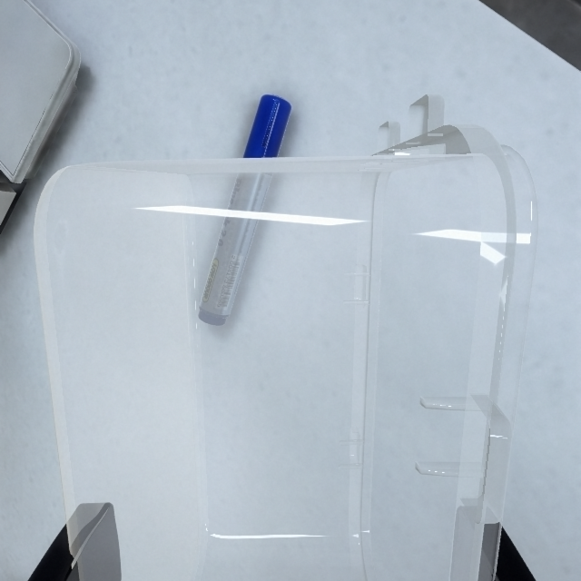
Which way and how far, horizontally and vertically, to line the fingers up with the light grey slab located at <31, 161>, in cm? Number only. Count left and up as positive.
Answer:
17.1, 8.9
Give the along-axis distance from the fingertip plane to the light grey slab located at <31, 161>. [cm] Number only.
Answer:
22.5
